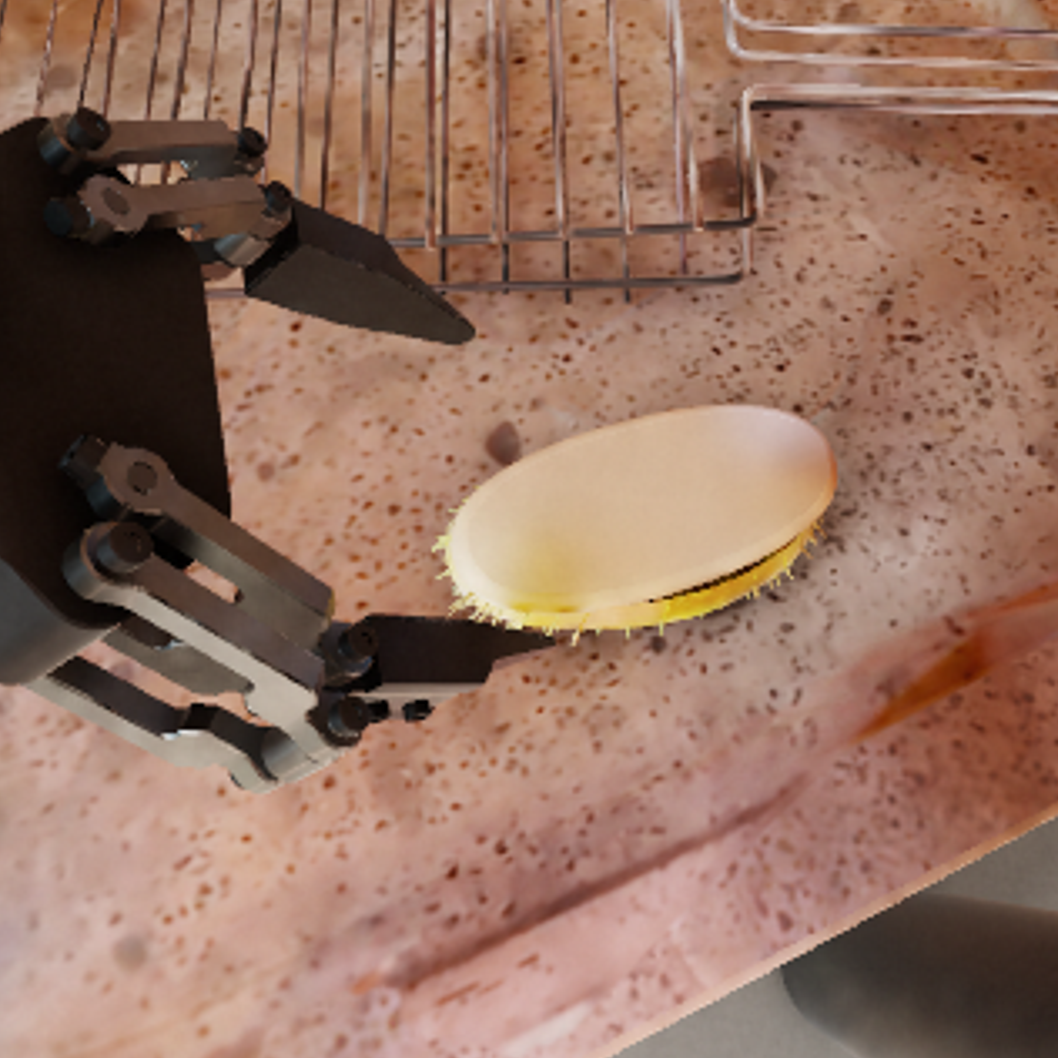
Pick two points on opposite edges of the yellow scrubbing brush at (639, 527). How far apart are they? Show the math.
Actual size ~ 5.9 cm
Edges: (614, 425), (663, 622)
Size in pixels = sqrt((663 - 614)**2 + (622 - 425)**2) = 203 px
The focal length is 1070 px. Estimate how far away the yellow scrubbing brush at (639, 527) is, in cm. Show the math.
Distance = focal length * actual size / size in pixels = 1070 * 5.9 / 203 = 31.1 cm
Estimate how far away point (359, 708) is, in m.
0.172
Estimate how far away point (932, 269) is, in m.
0.381
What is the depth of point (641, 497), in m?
0.302
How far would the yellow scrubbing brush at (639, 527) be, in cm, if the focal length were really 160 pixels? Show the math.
Distance = focal length * actual size / size in pixels = 160 * 5.9 / 203 = 4.7 cm
